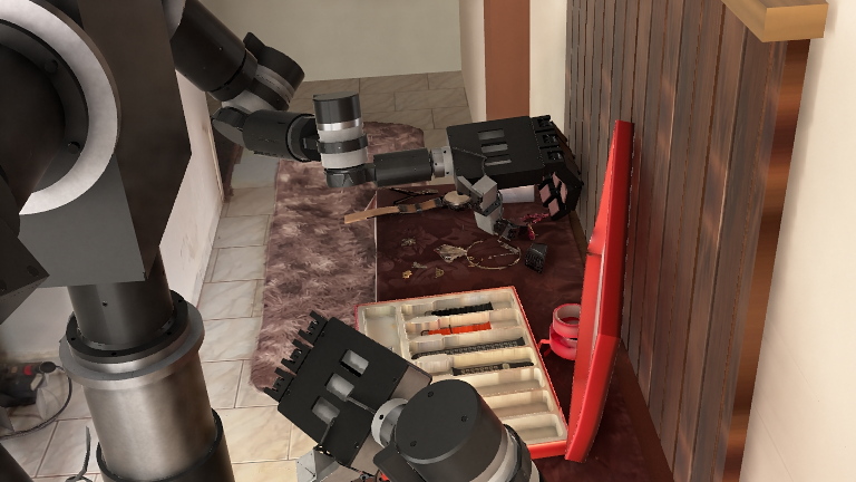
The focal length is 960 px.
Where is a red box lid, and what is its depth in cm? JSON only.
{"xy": [596, 324], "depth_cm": 121.0}
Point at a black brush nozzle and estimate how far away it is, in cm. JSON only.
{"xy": [537, 254], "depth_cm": 144.3}
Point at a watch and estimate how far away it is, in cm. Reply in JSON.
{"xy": [453, 203], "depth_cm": 159.6}
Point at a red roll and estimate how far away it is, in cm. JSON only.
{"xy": [565, 312], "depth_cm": 126.2}
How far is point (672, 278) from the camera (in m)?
1.018
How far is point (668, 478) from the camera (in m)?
1.076
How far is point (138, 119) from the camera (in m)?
1.008
